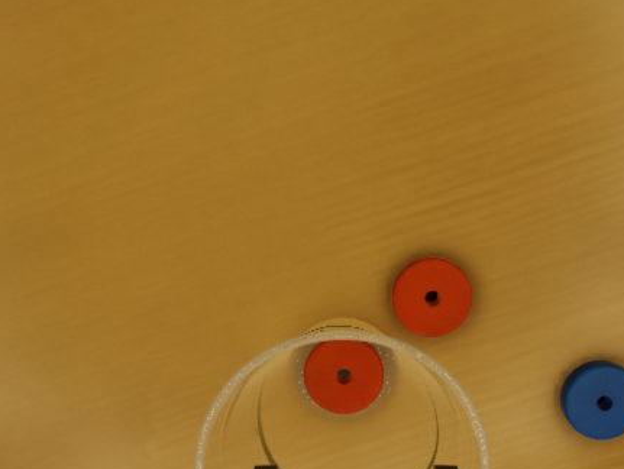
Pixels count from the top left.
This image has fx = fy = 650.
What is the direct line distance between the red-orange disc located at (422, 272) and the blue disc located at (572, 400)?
96 millimeters.
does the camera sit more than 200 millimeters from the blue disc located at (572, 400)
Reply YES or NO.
YES.
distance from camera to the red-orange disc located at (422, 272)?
300 millimeters.
